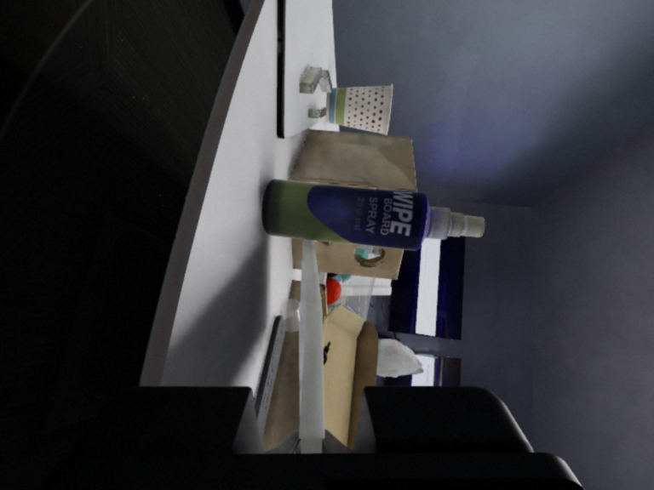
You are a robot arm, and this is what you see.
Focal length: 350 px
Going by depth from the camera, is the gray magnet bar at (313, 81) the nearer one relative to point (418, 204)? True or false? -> false
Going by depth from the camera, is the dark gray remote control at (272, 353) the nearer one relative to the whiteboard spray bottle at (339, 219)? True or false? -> false
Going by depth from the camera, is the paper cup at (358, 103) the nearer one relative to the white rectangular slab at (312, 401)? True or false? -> false
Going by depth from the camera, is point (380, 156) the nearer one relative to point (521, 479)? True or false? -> false
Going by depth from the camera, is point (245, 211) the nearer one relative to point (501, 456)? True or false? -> false
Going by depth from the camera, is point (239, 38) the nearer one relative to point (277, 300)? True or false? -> true
